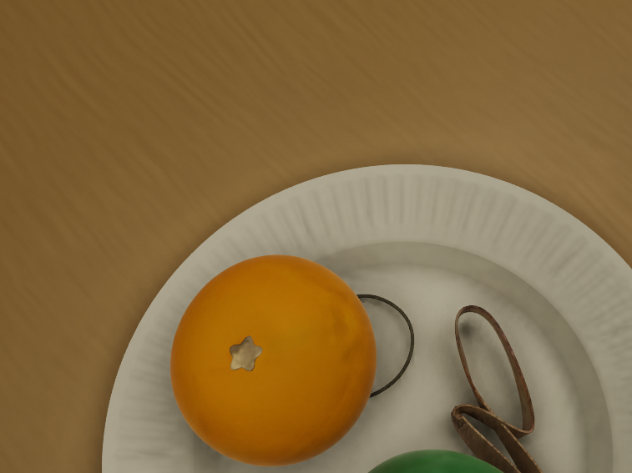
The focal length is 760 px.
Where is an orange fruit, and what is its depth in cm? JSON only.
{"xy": [269, 395], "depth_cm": 25.3}
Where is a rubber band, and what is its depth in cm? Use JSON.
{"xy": [483, 415], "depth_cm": 29.8}
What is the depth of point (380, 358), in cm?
31.9
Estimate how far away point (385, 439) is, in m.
0.307
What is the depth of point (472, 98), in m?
0.363
